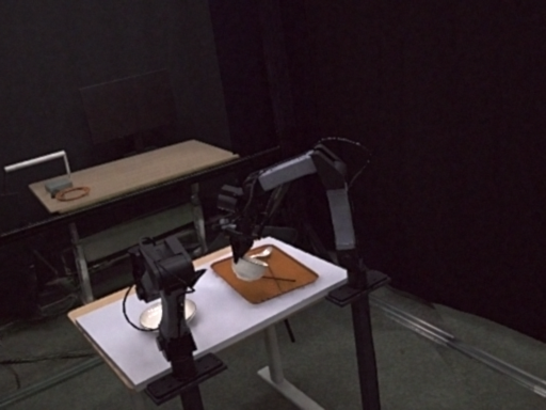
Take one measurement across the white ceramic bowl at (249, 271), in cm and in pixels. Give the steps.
True size ≈ 10.6 cm
Opposite edges: (232, 263), (264, 274)
Size in the image = sqrt((264 - 232)^2 + (274 - 263)^2) = 34 px
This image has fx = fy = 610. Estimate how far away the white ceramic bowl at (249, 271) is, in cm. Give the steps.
Distance = focal length * true size / size in the image = 610 * 10.6 / 34 = 190.2 cm
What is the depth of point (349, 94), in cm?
293.7
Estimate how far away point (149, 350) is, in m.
1.78
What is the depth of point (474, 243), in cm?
254.4
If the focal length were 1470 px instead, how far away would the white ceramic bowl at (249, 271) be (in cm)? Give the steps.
Distance = focal length * true size / size in the image = 1470 * 10.6 / 34 = 458.3 cm
